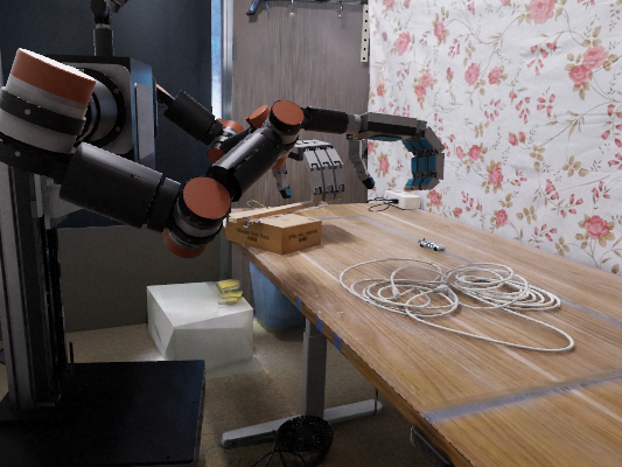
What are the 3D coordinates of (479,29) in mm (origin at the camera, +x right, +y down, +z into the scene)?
(484, -587, 1538)

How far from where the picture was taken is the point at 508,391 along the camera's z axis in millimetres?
682

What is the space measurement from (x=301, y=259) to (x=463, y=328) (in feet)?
1.484

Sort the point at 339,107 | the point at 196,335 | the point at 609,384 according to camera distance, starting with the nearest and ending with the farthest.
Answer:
the point at 609,384, the point at 196,335, the point at 339,107

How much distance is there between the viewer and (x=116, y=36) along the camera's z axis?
100.44 inches

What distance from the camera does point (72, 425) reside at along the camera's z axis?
137.3cm

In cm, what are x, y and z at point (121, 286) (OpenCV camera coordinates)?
(-102.8, 28.9, 282.9)

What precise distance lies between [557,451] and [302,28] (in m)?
2.744

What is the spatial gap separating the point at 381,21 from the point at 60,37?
153.3 cm

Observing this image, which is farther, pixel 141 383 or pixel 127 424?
pixel 141 383

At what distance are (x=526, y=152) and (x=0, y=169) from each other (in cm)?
134.0

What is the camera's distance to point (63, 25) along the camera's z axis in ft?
8.023

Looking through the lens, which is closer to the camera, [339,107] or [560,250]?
[560,250]

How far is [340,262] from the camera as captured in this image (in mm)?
1214

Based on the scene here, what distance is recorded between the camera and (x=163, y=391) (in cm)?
155.5

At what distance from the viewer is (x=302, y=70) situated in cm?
297.9

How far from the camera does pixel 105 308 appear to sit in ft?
9.258
